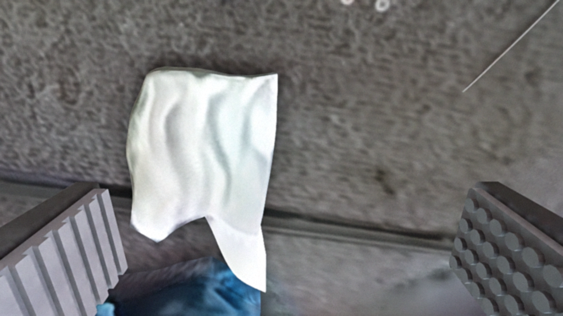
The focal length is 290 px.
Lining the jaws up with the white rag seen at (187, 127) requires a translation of 4.7 cm left and 0.3 cm up.
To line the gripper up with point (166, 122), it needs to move 5.6 cm left.
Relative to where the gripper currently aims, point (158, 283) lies 7.4 cm left and 9.3 cm down.
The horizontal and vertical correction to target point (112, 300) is 9.8 cm left and 9.6 cm down.
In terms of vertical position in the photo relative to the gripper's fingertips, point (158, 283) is further down.
